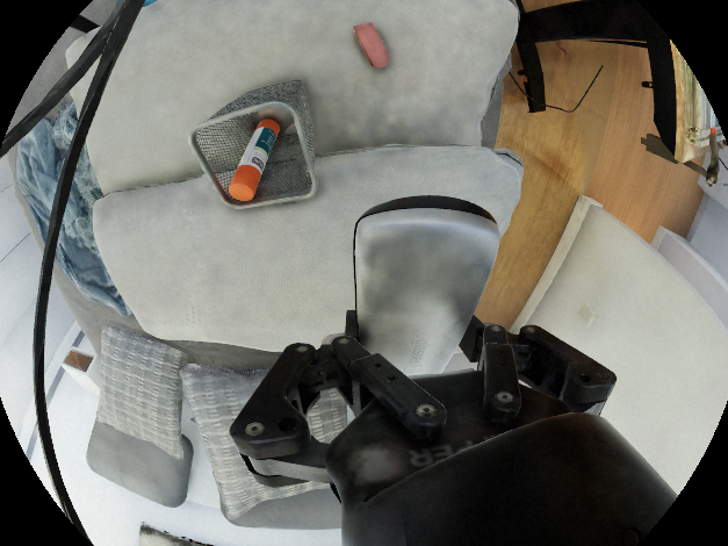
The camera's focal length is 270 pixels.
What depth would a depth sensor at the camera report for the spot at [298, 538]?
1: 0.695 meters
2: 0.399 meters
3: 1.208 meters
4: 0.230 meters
1
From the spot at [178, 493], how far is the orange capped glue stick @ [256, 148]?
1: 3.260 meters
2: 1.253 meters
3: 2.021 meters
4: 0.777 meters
2
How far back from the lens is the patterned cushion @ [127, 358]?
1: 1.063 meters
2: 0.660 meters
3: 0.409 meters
2
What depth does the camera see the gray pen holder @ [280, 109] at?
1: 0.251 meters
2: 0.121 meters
1
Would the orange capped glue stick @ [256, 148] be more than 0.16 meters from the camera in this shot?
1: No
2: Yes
2
